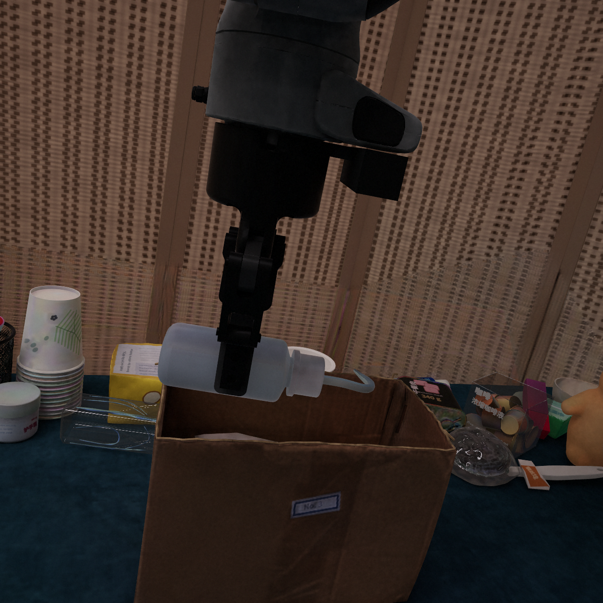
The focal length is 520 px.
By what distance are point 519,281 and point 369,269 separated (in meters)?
0.382

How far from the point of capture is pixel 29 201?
1.193 m

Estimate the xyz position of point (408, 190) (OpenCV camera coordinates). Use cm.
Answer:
(27.4, -28.4, 133.2)

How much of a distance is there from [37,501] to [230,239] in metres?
0.337

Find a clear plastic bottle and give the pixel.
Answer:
[129, 425]

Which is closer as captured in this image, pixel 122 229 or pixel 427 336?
pixel 122 229

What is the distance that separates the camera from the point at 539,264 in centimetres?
122.8

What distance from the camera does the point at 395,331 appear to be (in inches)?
55.85

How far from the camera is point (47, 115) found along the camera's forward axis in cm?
114.5

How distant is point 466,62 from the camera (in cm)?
121.7

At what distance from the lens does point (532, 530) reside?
58.5 centimetres

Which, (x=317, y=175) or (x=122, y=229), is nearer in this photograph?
(x=317, y=175)

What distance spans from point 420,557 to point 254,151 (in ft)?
1.145

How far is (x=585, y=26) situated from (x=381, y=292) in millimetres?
747

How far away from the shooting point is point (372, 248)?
140.5cm

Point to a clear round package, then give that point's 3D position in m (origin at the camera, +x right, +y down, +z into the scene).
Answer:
(491, 454), at (0.235, 0.189, 0.644)

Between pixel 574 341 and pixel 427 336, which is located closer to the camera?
pixel 574 341

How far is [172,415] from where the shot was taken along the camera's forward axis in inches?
19.22

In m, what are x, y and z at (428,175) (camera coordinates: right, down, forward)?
(0.318, -0.314, 1.303)
